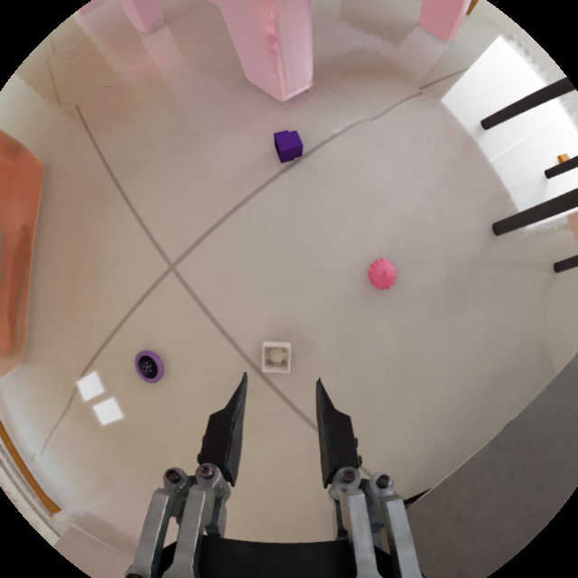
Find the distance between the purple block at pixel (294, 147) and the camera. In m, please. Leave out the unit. 0.176
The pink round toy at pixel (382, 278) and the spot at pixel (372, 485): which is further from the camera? pink round toy at pixel (382, 278)
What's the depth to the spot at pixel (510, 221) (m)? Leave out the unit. 0.167
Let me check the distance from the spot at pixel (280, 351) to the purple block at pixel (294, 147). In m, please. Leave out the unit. 0.166
